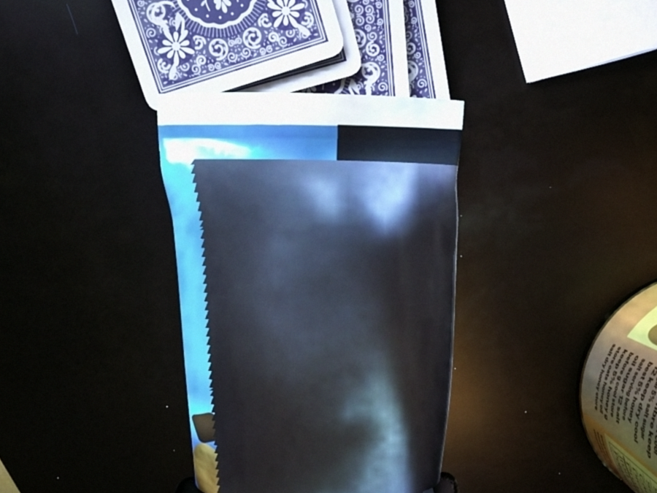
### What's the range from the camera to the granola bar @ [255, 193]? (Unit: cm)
~7.5 centimetres.

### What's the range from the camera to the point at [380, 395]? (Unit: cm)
~7.5 centimetres.

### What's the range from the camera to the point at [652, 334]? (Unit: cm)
~13.5 centimetres.

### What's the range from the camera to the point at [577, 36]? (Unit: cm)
~14.8 centimetres.

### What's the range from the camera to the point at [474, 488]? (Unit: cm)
~16.5 centimetres.

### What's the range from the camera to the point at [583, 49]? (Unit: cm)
~14.9 centimetres.

